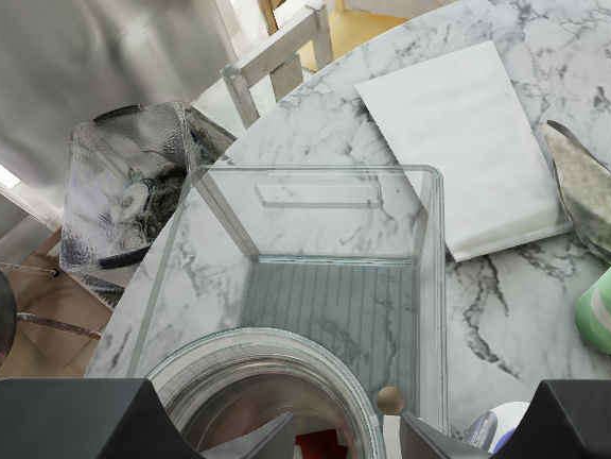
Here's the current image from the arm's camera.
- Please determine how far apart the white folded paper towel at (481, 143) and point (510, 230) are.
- About 3.5 inches.
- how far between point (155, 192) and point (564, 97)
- About 45.2 inches apart.
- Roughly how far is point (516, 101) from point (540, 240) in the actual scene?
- My estimate is 5.6 inches.
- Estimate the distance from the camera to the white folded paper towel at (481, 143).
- The white folded paper towel at (481, 143) sits about 14.8 inches away.
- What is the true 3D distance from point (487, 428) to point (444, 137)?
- roughly 10.3 inches
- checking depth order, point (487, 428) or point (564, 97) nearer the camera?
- Point (487, 428) is nearer.
